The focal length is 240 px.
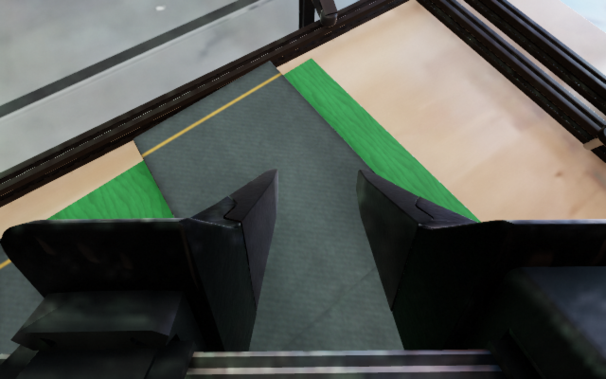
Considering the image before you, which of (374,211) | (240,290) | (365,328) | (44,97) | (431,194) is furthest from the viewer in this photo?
(44,97)

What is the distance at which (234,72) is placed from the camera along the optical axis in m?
0.278

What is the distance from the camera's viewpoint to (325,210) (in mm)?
146

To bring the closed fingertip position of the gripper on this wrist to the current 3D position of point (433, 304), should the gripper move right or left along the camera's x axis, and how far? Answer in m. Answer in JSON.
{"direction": "right", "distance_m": 0.025}

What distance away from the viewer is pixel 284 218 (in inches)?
5.66

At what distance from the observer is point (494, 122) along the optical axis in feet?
0.939

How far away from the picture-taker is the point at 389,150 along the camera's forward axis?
165mm

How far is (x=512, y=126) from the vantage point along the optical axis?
0.285 meters

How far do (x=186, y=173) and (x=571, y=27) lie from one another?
21.29 inches

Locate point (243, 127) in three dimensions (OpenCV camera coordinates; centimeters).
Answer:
(-4.0, -4.2, 16.3)

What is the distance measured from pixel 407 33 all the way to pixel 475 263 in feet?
1.261

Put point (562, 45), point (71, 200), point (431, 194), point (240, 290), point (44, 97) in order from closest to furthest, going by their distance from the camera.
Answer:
point (240, 290) → point (431, 194) → point (71, 200) → point (562, 45) → point (44, 97)

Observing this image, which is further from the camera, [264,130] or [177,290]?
[264,130]

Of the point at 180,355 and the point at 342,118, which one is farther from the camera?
the point at 342,118

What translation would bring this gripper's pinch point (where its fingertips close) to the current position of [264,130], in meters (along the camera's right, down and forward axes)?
(-0.032, -0.034, 0.052)

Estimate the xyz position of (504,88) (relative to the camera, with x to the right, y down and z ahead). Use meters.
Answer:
(0.255, -0.128, 0.303)

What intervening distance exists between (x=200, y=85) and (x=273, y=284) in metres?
0.248

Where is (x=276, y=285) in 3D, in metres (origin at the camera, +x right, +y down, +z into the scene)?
(-0.014, 0.053, 0.132)

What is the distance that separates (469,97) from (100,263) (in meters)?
0.375

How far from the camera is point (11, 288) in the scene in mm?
129

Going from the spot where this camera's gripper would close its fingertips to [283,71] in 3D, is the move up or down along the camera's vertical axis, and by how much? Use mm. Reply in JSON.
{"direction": "up", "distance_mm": 144}

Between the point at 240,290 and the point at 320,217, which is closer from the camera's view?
the point at 240,290

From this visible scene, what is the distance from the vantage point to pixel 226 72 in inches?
11.20

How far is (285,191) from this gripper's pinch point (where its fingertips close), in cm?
4.2

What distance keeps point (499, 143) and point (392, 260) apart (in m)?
0.294

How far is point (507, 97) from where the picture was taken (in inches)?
11.76

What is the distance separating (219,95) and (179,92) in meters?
0.132
